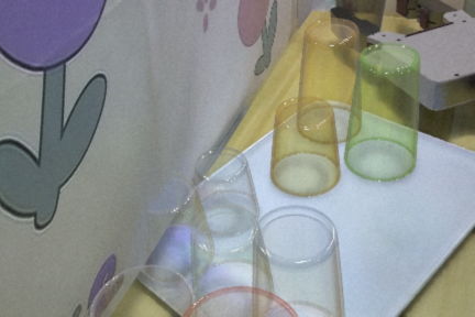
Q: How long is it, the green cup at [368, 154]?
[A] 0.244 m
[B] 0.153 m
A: B
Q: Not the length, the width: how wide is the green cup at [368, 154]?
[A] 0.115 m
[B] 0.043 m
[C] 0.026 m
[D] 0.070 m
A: D
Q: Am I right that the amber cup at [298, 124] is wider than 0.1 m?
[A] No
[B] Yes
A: A
